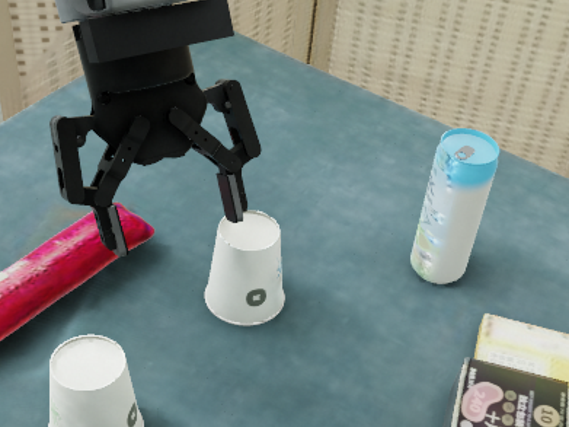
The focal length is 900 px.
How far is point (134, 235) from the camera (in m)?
0.805
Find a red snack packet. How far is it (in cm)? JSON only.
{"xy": [16, 286], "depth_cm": 73.0}
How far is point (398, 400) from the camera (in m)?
0.756
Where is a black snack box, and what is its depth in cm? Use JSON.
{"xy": [488, 414], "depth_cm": 69.7}
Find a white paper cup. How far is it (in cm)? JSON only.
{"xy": [90, 366], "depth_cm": 64.1}
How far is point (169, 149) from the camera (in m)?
0.644
